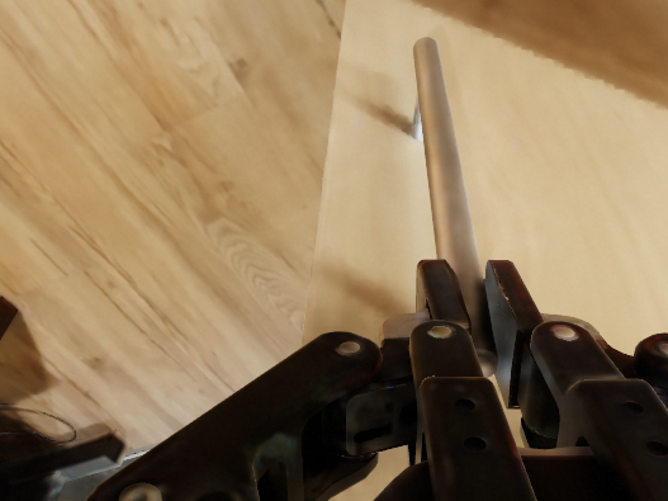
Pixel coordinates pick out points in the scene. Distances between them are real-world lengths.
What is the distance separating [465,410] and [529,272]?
14.0cm

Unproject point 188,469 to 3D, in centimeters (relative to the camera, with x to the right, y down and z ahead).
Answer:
(-2.0, 3.1, 9.0)

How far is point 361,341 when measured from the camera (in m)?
0.121

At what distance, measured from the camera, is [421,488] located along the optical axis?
8.8 centimetres

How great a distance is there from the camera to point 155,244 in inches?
37.87

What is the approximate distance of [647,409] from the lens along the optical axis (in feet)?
0.307

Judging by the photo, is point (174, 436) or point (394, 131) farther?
point (394, 131)

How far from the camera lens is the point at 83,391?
1.193 meters

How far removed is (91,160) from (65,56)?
0.473 ft

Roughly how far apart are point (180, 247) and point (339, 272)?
0.779m

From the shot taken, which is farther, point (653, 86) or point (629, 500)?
point (653, 86)

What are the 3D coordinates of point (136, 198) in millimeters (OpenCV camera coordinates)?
(-277, -73, 911)

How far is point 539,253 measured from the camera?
0.232 m

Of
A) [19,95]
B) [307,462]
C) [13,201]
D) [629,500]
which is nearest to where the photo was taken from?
[629,500]

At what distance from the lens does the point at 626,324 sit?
20.5cm

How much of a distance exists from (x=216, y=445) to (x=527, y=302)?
0.256ft

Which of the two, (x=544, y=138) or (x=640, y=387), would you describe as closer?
(x=640, y=387)

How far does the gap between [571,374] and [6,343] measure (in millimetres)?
1181

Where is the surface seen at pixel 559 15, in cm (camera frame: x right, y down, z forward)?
(15.5, -16.1, 43.4)

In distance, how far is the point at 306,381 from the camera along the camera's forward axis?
0.359 ft

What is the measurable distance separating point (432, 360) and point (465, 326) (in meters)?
0.022

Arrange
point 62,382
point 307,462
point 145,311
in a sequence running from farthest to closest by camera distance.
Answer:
point 62,382
point 145,311
point 307,462

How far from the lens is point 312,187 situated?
34.76 inches
